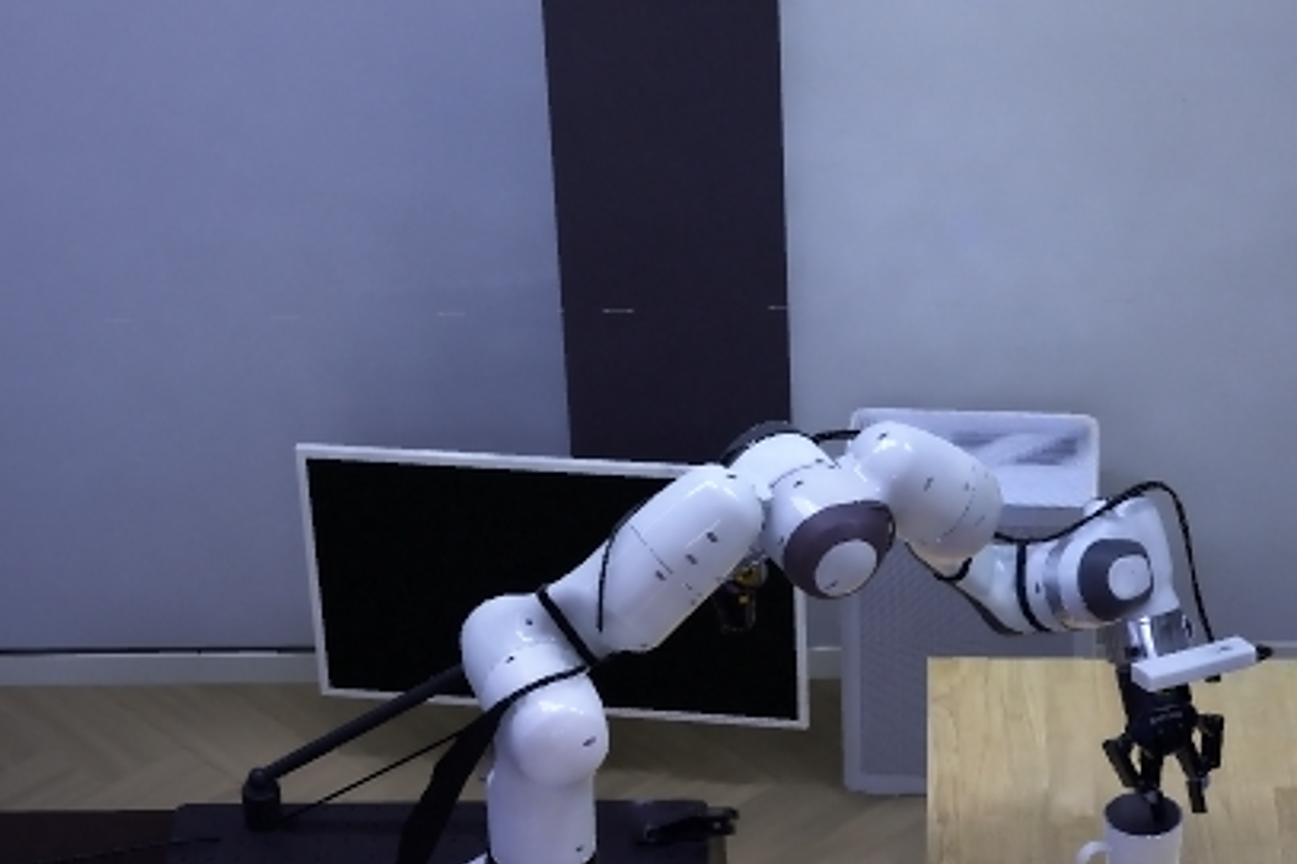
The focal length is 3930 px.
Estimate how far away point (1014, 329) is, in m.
5.61
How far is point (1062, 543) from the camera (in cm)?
417.7
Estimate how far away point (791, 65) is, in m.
5.43
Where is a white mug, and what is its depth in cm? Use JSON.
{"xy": [1136, 836], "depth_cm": 420.2}
